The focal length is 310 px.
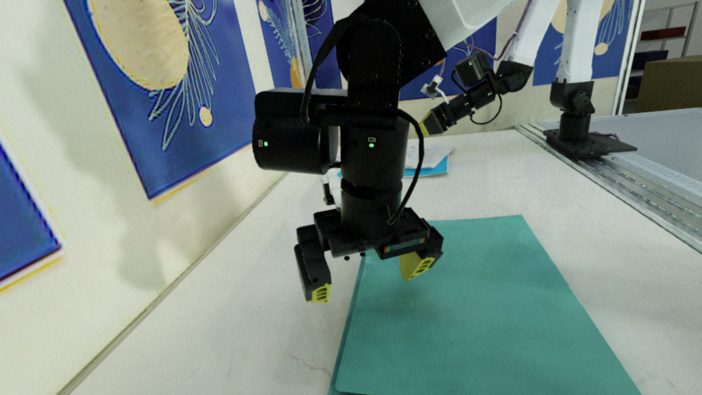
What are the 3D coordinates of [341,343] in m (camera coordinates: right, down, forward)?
(-0.010, 0.156, 0.330)

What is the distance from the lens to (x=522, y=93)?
1057 millimetres

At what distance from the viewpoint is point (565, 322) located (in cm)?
29.5

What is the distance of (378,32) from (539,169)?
657 mm

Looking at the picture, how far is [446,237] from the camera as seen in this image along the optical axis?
46.9 cm

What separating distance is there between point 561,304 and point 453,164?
1.722 feet

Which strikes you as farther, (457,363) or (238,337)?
(238,337)

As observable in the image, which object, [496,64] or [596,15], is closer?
[596,15]

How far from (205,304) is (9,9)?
37.7 cm

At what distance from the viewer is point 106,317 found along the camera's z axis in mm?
380

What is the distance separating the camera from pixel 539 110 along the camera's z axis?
1070 millimetres

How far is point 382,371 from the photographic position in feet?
0.93

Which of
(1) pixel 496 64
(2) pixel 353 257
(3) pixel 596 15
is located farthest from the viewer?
(1) pixel 496 64

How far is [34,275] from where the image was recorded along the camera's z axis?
0.31 metres

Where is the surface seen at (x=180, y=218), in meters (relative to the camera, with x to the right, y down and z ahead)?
(-0.282, 0.035, 0.508)

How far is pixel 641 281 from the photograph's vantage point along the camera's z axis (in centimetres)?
35.6

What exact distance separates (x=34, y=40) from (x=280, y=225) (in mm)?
409
